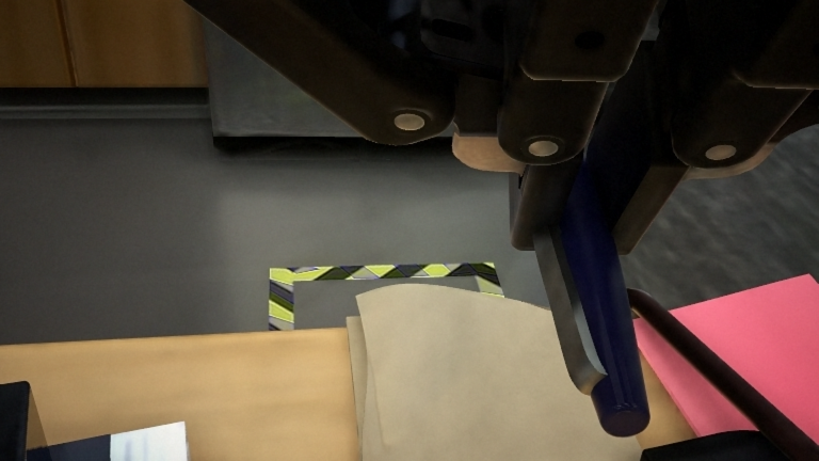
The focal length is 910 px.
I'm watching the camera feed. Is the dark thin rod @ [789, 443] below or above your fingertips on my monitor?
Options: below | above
below
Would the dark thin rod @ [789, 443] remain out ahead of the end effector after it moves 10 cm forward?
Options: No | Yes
No
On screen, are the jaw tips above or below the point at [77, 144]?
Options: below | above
below
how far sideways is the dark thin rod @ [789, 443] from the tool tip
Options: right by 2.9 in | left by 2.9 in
right by 2.9 in
